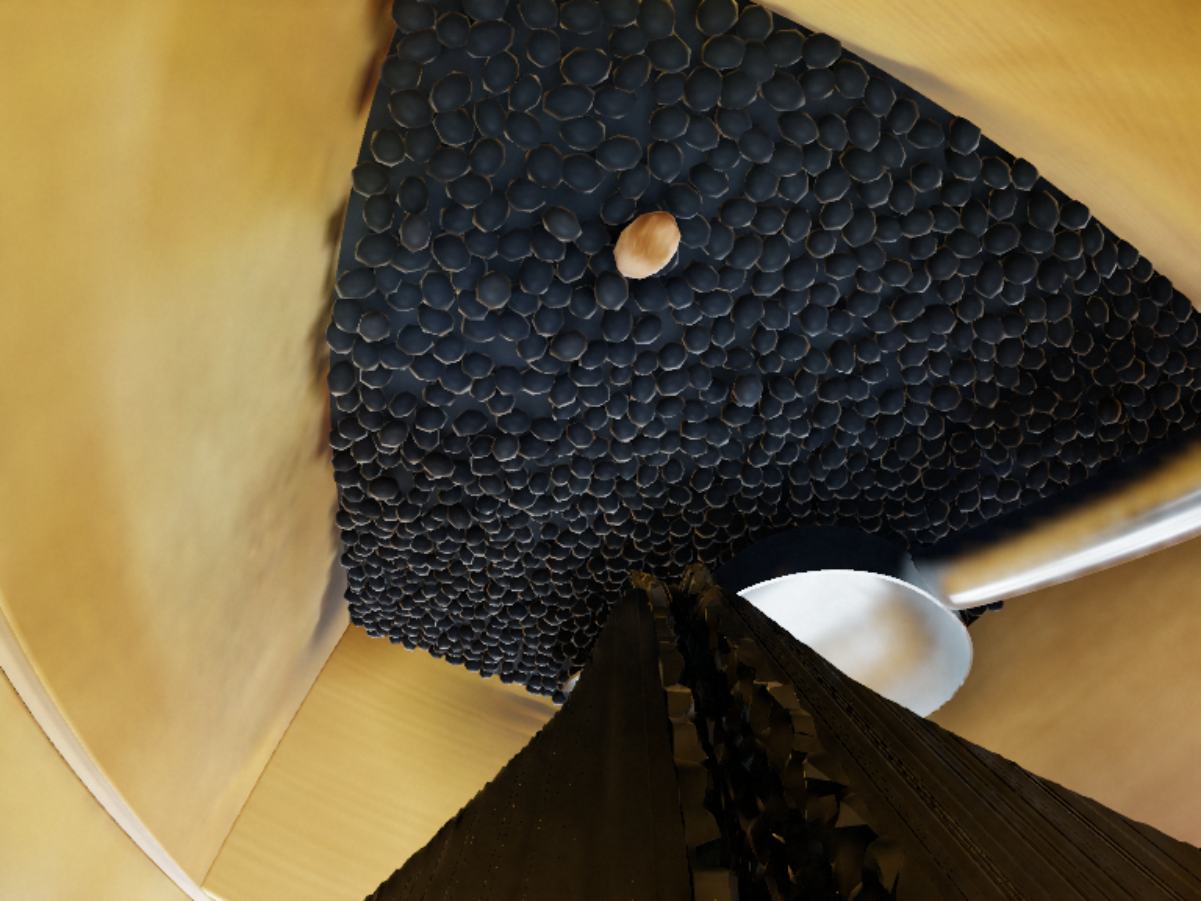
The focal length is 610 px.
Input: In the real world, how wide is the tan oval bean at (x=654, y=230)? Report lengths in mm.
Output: about 11 mm
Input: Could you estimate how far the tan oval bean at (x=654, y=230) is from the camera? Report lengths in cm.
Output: about 11.6 cm
